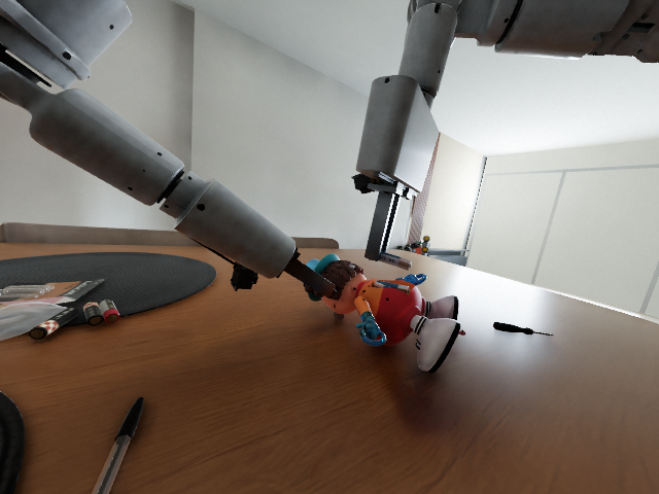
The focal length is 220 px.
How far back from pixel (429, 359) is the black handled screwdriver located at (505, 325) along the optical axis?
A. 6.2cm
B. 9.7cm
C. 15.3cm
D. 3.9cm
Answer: C
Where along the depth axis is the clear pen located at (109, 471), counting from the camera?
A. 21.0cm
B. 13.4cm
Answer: B
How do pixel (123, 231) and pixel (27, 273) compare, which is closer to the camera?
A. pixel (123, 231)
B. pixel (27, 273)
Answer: B
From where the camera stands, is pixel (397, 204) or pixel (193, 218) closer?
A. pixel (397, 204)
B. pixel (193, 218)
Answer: B
